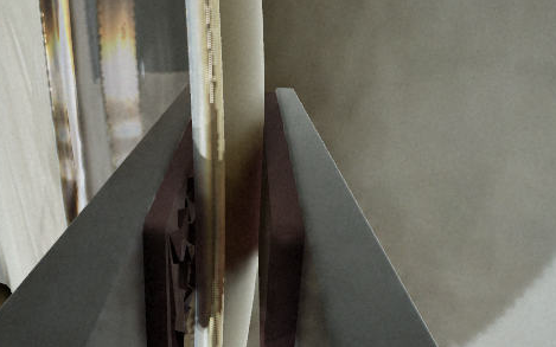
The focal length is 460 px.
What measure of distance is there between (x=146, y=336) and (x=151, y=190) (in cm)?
1.4

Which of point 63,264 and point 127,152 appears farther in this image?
point 127,152

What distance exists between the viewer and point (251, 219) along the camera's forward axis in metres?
0.06

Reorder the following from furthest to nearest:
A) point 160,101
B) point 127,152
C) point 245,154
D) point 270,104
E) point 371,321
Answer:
point 127,152 > point 160,101 > point 270,104 > point 245,154 > point 371,321

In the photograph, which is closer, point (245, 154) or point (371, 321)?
point (371, 321)

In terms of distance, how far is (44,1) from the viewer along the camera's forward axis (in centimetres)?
29.7

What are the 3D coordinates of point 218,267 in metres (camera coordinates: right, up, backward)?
(-0.006, -0.010, -0.049)

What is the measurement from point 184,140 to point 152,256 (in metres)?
0.02

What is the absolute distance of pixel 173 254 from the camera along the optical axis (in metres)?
0.04

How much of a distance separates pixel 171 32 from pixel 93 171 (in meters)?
0.18

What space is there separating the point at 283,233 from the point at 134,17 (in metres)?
0.18

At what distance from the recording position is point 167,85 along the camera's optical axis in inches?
6.46

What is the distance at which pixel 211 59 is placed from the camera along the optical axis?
43 millimetres

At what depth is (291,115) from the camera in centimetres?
7.2

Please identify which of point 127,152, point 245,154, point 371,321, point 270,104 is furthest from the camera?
point 127,152

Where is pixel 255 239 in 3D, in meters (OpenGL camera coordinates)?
(-0.003, -0.010, -0.068)

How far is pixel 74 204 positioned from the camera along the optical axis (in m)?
0.31

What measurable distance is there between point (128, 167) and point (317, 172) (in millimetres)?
21

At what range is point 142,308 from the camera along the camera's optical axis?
0.04m

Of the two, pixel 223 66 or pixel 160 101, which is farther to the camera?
pixel 160 101

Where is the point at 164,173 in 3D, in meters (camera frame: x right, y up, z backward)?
(-0.012, 0.000, -0.049)

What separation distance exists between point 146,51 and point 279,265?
0.539 ft

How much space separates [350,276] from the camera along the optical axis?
0.109 ft
